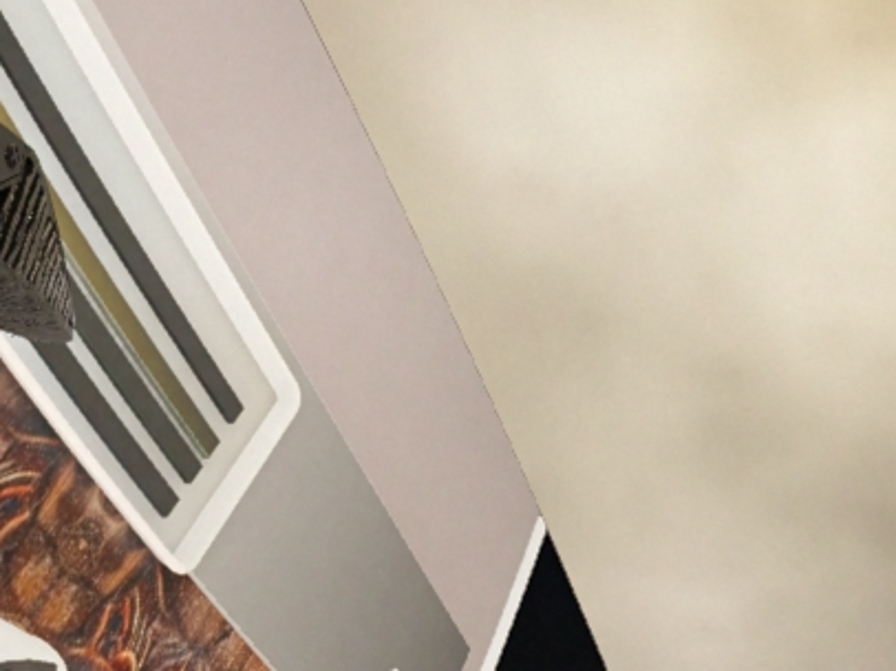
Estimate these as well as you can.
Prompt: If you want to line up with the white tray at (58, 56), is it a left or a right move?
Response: left

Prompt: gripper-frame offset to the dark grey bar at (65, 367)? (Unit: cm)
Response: left by 6.1 centimetres; up by 5.5 centimetres; forward by 12.2 centimetres

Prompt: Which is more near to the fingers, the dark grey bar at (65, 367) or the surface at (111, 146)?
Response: the dark grey bar at (65, 367)

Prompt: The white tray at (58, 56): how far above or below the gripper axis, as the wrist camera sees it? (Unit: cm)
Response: up by 18.9 centimetres

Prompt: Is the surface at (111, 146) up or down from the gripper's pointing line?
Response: up

